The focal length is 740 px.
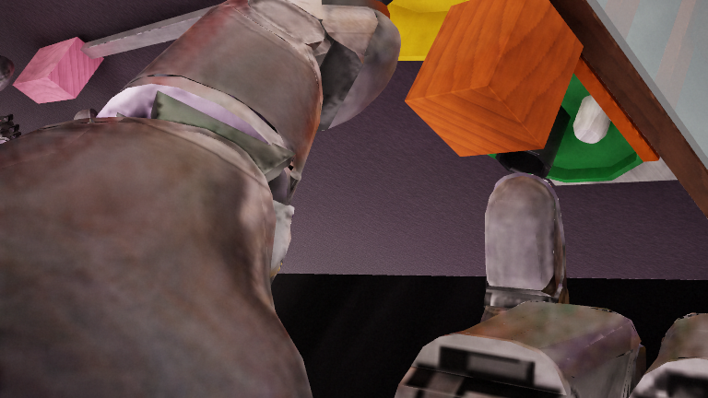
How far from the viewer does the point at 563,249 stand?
14.8 centimetres

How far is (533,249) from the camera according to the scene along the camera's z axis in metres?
0.140

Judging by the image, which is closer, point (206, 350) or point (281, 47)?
point (206, 350)

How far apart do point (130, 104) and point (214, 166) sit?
0.015m

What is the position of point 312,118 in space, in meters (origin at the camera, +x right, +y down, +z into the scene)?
(-0.005, -0.010, 0.090)

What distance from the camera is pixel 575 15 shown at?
0.458 feet

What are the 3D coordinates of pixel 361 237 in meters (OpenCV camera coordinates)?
(0.005, 0.025, 0.490)

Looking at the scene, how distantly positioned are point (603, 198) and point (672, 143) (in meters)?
0.161

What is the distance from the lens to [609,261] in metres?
0.366

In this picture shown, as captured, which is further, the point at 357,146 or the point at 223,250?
the point at 357,146

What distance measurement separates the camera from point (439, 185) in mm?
374

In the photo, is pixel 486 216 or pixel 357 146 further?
pixel 357 146

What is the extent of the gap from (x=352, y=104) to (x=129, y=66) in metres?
0.329

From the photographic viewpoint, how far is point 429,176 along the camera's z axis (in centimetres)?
37.0

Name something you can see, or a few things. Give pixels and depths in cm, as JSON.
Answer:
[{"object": "pink block", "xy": [66, 78], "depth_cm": 39.2}]

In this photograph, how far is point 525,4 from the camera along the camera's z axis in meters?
0.128

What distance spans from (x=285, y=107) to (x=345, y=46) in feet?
0.077

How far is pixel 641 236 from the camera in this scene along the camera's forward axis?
33.1cm
